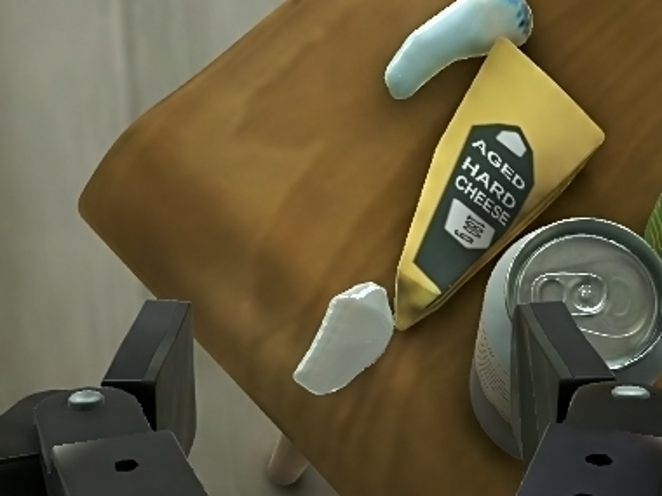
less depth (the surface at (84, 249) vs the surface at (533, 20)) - The surface at (533, 20).
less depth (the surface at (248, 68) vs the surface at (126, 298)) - The surface at (248, 68).
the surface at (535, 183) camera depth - 49.6 centimeters.
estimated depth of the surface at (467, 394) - 48.7 centimeters.
